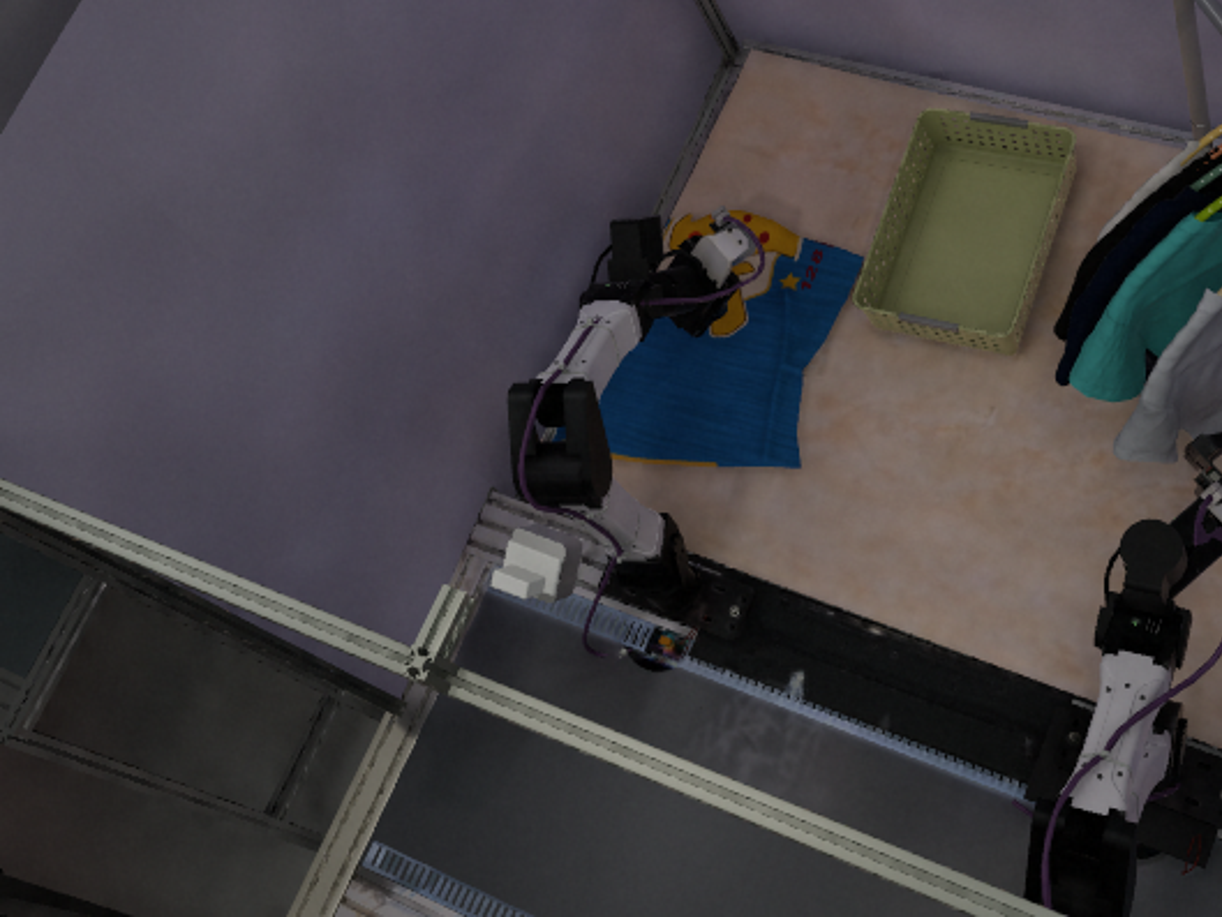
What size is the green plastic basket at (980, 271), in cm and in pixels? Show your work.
Physical size ≈ 30.7 cm
Edges: (929, 339), (1002, 115)
Apparent size = √((1002 - 929)² + (339 - 115)²) = 236 px
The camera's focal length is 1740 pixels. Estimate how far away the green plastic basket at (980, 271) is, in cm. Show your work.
Depth = focal length × physical size / apparent size = 1740 × 30.7 / 236 = 226.3 cm
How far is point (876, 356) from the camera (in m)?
2.240
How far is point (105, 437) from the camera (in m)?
1.680
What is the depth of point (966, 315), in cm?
222.3
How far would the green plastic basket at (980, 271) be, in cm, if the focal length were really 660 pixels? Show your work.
Depth = focal length × physical size / apparent size = 660 × 30.7 / 236 = 85.9 cm
